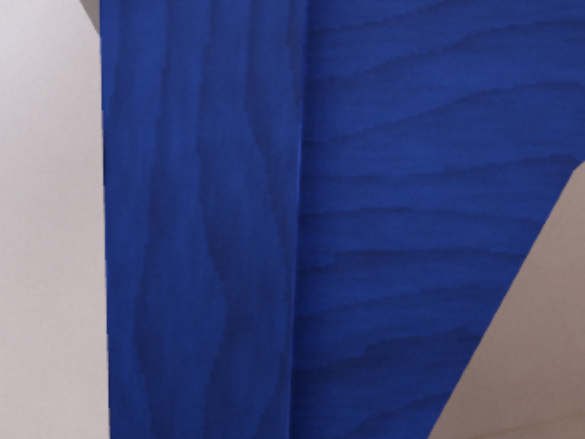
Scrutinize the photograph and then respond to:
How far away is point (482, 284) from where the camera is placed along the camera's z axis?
0.090 m

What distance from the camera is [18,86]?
0.514m

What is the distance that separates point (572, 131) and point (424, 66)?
1.7 cm

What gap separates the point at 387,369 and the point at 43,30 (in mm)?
514

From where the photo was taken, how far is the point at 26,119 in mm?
509

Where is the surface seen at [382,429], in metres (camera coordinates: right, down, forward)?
(0.011, 0.025, 0.093)

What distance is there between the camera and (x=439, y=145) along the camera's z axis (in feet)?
0.286

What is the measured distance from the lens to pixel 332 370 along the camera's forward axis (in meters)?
0.091

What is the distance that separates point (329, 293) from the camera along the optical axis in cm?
8.9

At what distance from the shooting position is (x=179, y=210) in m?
0.082

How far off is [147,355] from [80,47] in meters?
0.520

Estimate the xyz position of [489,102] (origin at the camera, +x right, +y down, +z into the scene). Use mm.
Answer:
(21, -12, 87)

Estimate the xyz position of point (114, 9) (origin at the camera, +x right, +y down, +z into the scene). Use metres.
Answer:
(-0.017, -0.020, 0.078)

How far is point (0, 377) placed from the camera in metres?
0.426

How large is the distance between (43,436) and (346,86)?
1.305ft

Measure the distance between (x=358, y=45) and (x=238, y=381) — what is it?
0.037 metres

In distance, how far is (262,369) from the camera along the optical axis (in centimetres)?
8.6
